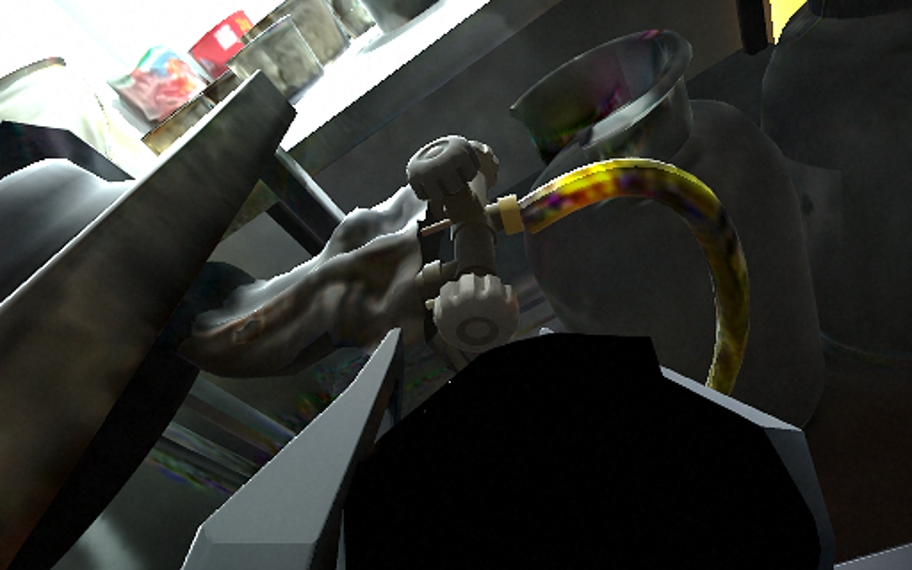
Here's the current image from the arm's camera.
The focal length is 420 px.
If you want to line up with the gas hose near (x=622, y=177), is it a left or a right move? Right.
Is point (x=298, y=289) less than 6 cm from where the fingers end? (yes/no) No.
Along the approach axis only, how far from the fingertips to the gas hose near (x=622, y=177)? 6.3 cm.
How far to go forward till I'm level with point (x=570, y=189)? 6.4 cm.
Could you work out how far sideways the hand must move to line up with point (x=570, y=189)? Right: 4.2 cm.
What is the Euclidean distance from the gripper fingertips to point (x=385, y=225)? 10.7 cm.
